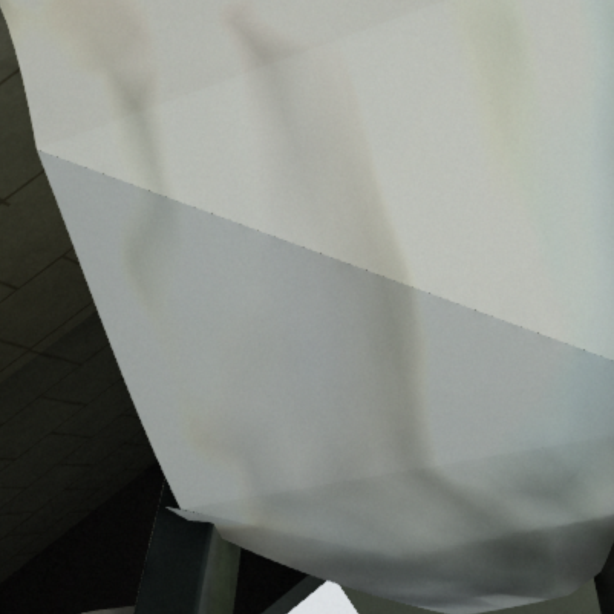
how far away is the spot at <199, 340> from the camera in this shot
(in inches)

about 3.3 inches

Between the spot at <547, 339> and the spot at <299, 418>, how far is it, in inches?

about 1.1 inches

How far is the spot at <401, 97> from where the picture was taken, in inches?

about 3.2 inches

